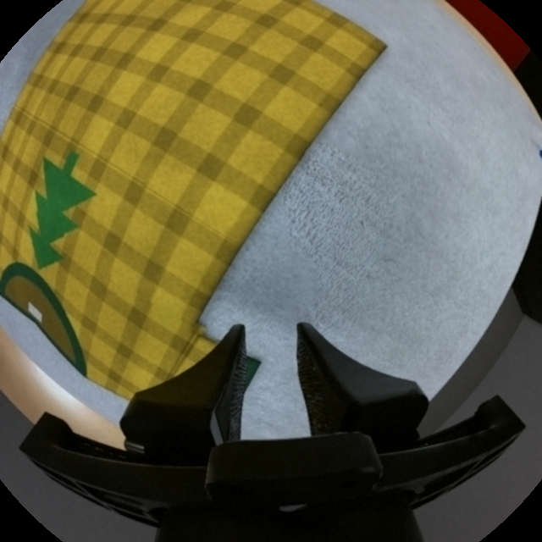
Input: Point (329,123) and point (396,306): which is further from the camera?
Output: Depth comparison of point (329,123) and point (396,306): the farther is point (396,306).
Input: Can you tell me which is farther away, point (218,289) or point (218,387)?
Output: Of point (218,289) and point (218,387), the one with the larger depth is point (218,289).
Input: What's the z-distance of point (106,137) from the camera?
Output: The estimated depth of point (106,137) from the camera is 123mm.
